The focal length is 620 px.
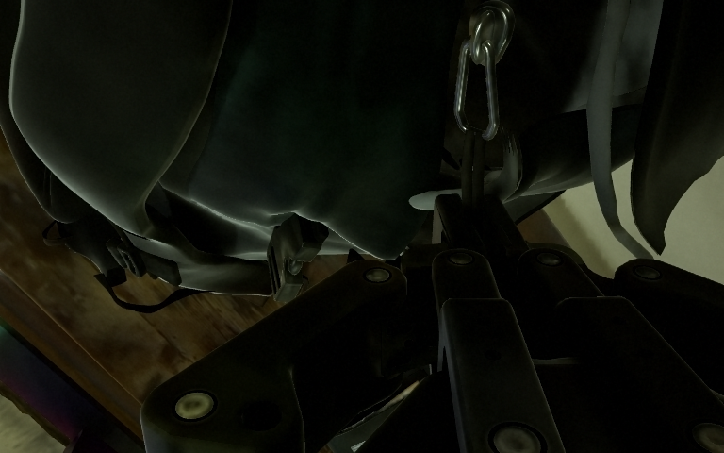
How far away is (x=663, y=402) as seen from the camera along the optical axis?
0.278 feet

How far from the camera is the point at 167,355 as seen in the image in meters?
0.489

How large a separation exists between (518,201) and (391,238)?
0.092m

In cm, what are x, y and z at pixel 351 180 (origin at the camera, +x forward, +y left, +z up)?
(19.0, 0.3, 1.4)

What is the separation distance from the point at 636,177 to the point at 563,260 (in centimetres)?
2.2

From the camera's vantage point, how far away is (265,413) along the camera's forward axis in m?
0.092

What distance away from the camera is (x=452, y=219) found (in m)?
0.154

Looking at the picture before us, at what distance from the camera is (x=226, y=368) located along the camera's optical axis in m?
0.097

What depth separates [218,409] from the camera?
0.089 m

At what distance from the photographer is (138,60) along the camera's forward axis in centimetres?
14.9

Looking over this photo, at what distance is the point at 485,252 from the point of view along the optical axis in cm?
13.9

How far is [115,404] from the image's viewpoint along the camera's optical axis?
126.4 cm

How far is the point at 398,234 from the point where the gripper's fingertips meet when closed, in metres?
0.047

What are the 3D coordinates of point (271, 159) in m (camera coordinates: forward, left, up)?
(0.189, 0.027, 0.021)

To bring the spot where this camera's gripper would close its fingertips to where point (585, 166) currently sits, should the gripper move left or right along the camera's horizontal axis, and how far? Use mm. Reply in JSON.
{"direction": "right", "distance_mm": 37}

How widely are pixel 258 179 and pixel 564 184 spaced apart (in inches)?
3.96

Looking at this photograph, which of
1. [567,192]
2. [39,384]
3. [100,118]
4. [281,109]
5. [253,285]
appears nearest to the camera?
[281,109]

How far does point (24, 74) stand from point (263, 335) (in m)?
0.139

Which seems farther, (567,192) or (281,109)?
(567,192)

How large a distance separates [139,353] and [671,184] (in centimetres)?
43.1

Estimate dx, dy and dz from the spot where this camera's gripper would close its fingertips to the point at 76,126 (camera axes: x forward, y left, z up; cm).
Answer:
(1.7, 11.8, 3.1)

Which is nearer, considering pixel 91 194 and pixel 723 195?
pixel 91 194

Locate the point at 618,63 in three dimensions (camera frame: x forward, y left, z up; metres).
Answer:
(0.232, -0.096, 0.061)

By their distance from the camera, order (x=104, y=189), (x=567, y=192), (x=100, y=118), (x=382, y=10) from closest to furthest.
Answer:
(x=382, y=10) → (x=100, y=118) → (x=104, y=189) → (x=567, y=192)

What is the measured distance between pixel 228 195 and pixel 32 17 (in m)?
0.084

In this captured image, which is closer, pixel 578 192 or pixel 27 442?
pixel 578 192

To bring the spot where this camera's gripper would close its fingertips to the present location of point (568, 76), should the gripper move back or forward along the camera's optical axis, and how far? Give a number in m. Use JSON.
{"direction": "forward", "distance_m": 0.083}
